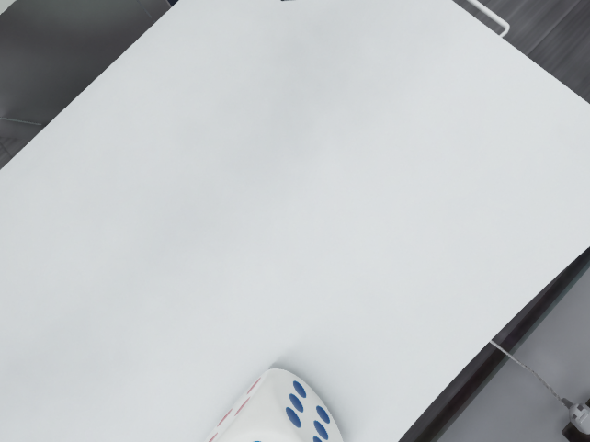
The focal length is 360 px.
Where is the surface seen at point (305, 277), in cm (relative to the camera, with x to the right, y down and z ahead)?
(1.4, 4.3, 34.6)

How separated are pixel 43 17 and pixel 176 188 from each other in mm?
360

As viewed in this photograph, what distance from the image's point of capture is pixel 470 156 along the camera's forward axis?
0.316 meters

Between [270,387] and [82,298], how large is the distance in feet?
0.669

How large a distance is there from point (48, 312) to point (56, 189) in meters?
0.113

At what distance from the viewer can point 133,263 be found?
372 mm

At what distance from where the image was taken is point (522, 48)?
88.5 cm

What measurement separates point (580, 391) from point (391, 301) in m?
0.581

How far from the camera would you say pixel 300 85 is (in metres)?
0.339

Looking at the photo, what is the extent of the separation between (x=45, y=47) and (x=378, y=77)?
0.500m

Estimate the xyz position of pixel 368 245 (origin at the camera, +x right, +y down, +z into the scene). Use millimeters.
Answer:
(70, 16, 335)

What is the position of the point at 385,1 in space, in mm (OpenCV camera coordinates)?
(94, -226, 320)

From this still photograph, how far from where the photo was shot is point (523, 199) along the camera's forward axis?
0.311 meters

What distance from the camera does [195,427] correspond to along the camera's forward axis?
14.46 inches

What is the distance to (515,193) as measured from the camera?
31.1 centimetres

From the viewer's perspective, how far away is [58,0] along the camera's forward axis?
47.2cm

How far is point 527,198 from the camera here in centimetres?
31.0
